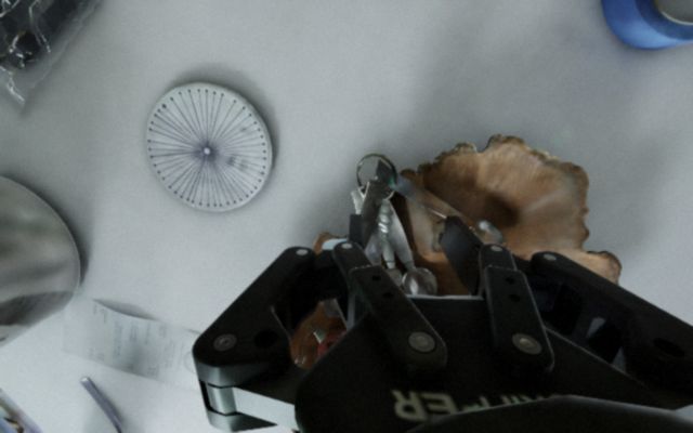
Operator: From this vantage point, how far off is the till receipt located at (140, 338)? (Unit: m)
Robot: 0.305
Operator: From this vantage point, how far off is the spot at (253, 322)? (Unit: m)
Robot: 0.081
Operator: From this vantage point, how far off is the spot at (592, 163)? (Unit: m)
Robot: 0.235
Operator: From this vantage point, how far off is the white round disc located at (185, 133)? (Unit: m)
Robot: 0.236
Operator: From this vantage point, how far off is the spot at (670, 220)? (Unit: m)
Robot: 0.244
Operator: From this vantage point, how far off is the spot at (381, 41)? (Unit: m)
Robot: 0.218
